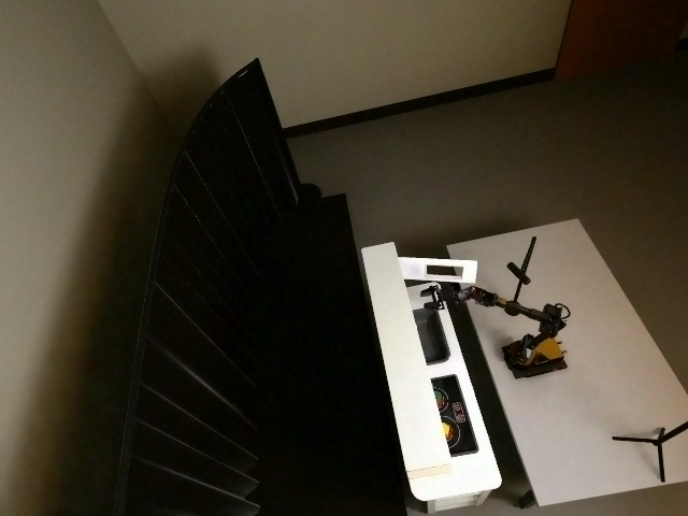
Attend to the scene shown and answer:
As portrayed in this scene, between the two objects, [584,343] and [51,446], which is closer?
[51,446]

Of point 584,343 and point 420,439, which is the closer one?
point 420,439

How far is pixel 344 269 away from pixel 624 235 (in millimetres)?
1618

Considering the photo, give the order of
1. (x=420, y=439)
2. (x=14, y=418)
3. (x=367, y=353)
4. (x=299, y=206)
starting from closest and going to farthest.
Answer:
(x=420, y=439) < (x=14, y=418) < (x=367, y=353) < (x=299, y=206)

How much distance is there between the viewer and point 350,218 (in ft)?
9.46

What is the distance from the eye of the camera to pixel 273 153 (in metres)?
2.61

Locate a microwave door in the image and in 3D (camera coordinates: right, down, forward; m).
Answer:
[418,269], at (0.261, 0.039, 1.510)

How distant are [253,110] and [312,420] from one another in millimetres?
1662

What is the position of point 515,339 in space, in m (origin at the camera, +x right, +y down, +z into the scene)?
(0.703, 0.333, 1.774)

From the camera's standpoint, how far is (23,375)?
1.49 metres

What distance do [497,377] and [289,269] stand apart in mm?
1443

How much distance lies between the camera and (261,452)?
2094 mm

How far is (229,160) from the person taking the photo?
7.667 ft

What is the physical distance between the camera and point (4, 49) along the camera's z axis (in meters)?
1.73

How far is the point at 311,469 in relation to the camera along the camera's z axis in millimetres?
2013

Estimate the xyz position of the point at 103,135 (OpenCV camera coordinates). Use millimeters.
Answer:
(-1286, -653, 2315)

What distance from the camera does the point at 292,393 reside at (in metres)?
2.24

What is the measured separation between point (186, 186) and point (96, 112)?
83.4 centimetres
